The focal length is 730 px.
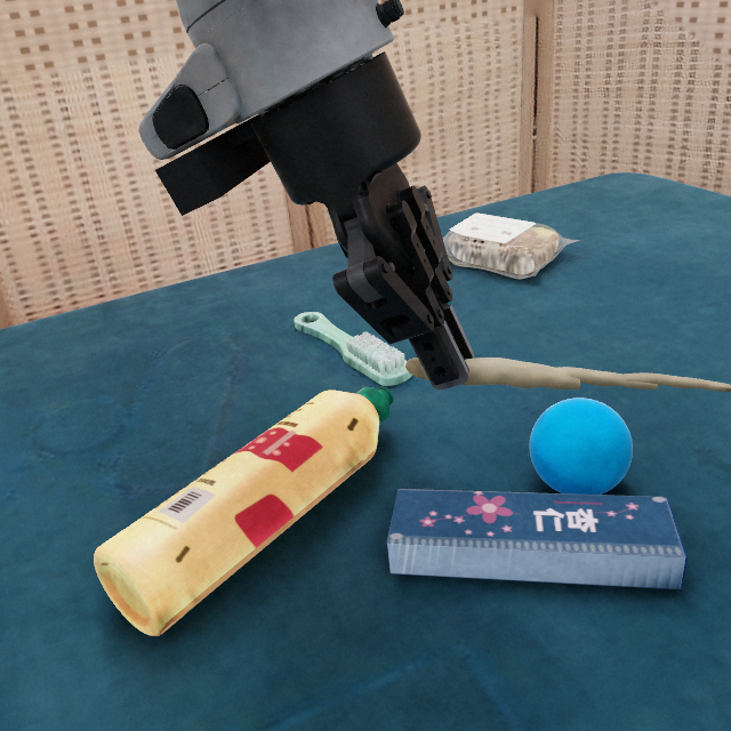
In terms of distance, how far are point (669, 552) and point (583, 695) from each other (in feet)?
0.299

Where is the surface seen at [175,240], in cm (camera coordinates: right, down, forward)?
(-27.5, -18.1, 105.1)

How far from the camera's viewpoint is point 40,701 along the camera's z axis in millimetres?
374

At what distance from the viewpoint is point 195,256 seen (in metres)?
1.074

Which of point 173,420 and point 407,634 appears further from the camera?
point 173,420

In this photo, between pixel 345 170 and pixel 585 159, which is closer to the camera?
pixel 345 170

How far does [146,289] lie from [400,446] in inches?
25.70

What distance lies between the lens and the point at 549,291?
2.420ft

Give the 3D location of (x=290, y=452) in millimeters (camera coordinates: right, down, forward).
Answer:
(-46, 54, 448)

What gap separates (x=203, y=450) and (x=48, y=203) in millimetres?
572

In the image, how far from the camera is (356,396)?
50.2 cm

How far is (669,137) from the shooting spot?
1088 millimetres

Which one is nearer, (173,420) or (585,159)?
(173,420)

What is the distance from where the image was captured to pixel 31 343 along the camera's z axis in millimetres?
745

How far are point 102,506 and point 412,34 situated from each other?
876 mm

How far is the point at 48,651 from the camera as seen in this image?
1.315 feet

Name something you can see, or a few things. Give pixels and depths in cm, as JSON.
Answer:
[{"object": "blue patterned box", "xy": [639, 555], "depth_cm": 38.9}, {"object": "blue ball", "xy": [565, 440], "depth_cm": 43.7}, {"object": "long beige stick", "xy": [482, 370], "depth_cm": 40.9}, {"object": "clear plastic package", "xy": [475, 242], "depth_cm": 78.9}, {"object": "yellow bottle", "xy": [273, 465], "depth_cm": 43.8}]

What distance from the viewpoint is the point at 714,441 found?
19.93 inches
